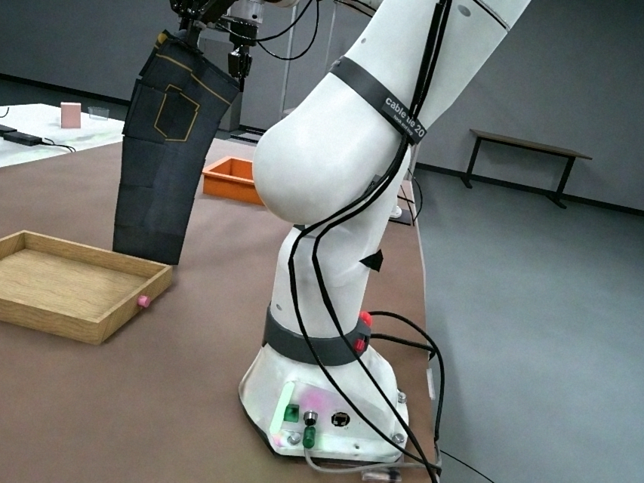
What distance separates the denim trousers seen at 175,162 from the camera? Tell me briefly.
Roughly 81.7cm.
Give me the range from the camera to the box seen at 101,295. Tell me briefly.
79.2cm.
what is distance of the spot at pixel 494,438 to the camera
Tell me briefly.
164.8cm, roughly.
Please tell me the depth of the spot at pixel 411,61 as seen from the camera. Tell me briefly.
38.0cm, roughly.
Quick sanity check: the adapter seen at 8,136 more than 72cm out from the camera?
Yes
what is distance of the spot at pixel 183,337 to the camera
Tell me briefly.
About 72.6cm.
Find the depth of the spot at pixel 16,394. Tell me briefly.
Close to 56.8cm.
